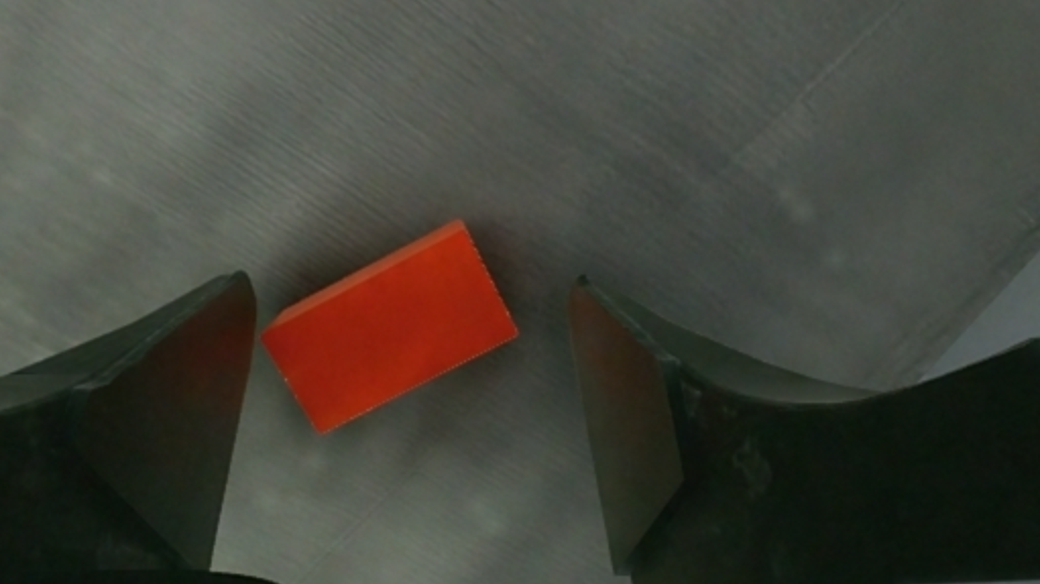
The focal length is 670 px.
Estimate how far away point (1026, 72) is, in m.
0.16
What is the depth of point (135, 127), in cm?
15.4
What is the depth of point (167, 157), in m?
0.16
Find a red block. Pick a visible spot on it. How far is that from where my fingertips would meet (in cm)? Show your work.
Where the fingertips would meet: pixel (405, 269), depth ≈ 14.5 cm
Red block: pixel (406, 318), depth ≈ 14.3 cm
Forward = object depth − fingertip depth = 14.3 − 14.5 = -0.2 cm
Right of the fingertips ≈ 0.0 cm
Down from the fingertips ≈ 1.1 cm
Straight-line distance = √(forward² + right² + down²) = √((-0.2)² + 0.0² + 1.1²) = 1.1 cm
